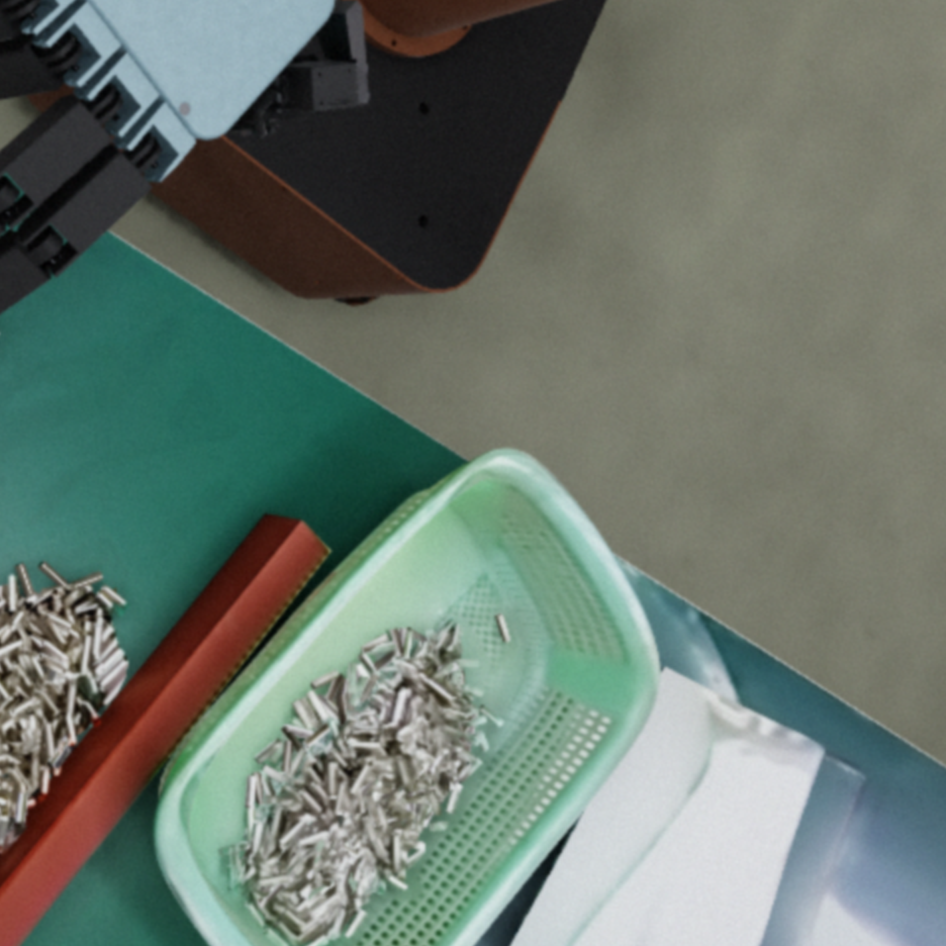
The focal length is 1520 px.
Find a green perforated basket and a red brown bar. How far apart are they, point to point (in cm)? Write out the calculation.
Green perforated basket: pixel (509, 545), depth ≈ 89.5 cm
Red brown bar: pixel (276, 565), depth ≈ 80.2 cm
Offset across the image ≈ 13.9 cm
Depth offset = 89.5 - 80.2 = 9.3 cm
Distance = √(offset across the image² + depth offset²) = √(13.9² + 9.3²) = 16.7 cm
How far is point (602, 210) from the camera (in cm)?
198.0
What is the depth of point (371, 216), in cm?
144.0
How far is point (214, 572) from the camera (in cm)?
82.5
